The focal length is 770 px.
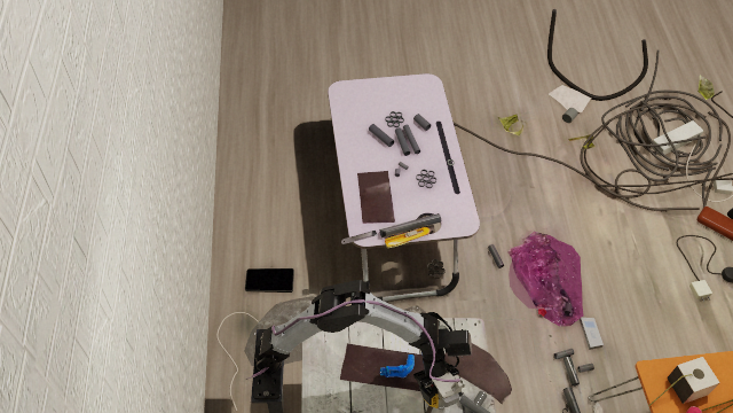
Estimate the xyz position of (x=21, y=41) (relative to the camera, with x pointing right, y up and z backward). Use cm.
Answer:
(-44.8, 21.3, -99.4)

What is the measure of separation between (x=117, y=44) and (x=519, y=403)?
158.9cm

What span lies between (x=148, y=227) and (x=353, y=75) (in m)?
1.669

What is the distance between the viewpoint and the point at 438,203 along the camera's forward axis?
246.8 centimetres

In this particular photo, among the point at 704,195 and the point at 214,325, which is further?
the point at 704,195

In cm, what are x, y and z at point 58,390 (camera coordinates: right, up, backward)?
(-42.9, -25.6, -107.0)

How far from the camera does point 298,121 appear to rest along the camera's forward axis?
3031 mm

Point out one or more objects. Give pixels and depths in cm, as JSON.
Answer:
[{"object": "purple plastic bag", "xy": [549, 264], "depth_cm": 259.1}, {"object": "folding side table", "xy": [450, 203], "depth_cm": 247.0}, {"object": "white paper", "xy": [578, 100], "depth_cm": 311.4}, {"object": "black phone", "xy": [270, 282], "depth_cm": 258.6}]

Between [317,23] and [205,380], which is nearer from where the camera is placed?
[205,380]

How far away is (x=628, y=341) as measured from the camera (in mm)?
2499

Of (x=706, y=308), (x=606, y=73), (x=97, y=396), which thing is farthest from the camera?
(x=606, y=73)

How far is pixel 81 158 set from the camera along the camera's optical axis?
122.9cm

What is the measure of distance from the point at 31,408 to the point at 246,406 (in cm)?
141.9

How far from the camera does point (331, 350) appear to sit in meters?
2.118

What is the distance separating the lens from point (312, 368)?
82.09 inches

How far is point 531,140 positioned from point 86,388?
2.174 metres

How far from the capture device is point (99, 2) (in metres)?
1.377

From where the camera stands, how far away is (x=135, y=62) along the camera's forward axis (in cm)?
164.4
